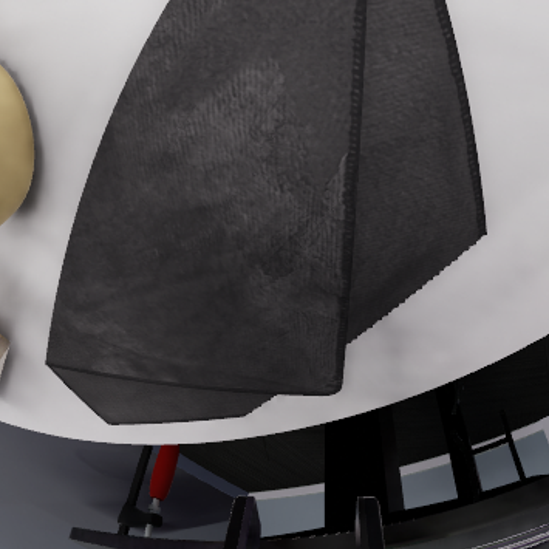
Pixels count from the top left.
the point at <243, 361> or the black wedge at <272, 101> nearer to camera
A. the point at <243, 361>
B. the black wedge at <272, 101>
B
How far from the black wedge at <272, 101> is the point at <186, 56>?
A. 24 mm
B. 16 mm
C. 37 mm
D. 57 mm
C
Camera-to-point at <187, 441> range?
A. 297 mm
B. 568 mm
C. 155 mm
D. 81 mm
A
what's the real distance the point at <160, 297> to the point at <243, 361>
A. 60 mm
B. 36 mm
A
